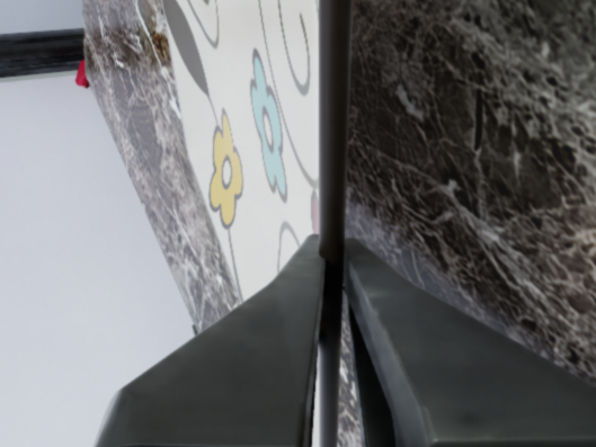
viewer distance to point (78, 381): 49cm
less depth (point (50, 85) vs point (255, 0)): point (255, 0)
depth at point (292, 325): 9cm
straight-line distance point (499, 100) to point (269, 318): 12cm
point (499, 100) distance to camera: 18cm
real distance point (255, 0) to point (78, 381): 39cm
